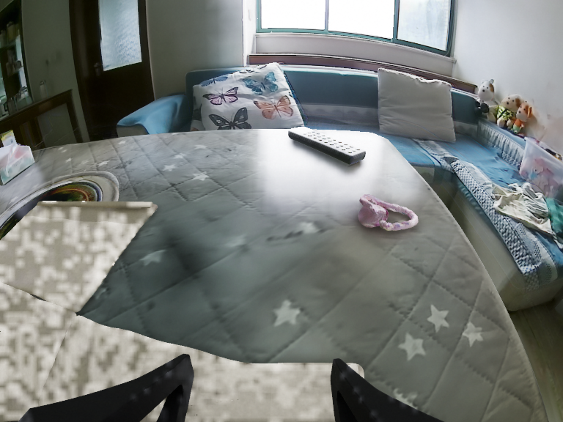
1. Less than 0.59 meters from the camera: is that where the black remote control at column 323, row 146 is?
yep
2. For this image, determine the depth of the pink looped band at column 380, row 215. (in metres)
~0.256 meters
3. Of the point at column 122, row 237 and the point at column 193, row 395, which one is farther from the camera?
the point at column 122, row 237
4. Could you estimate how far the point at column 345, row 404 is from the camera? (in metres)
~0.079 meters
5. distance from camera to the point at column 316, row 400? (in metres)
~0.121 meters
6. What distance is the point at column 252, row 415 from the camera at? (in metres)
~0.113 meters
